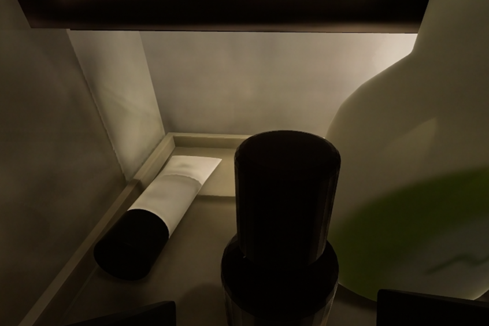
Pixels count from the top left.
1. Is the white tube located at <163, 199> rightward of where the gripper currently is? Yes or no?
no
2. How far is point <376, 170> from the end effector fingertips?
4.9 centimetres
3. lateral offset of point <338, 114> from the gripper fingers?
2.3 centimetres right
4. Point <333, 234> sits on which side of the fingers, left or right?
right
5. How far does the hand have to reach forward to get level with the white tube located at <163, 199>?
6.6 centimetres
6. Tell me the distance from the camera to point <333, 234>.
9.5 centimetres
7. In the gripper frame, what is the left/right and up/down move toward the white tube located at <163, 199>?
5.2 centimetres left and 2.3 centimetres up
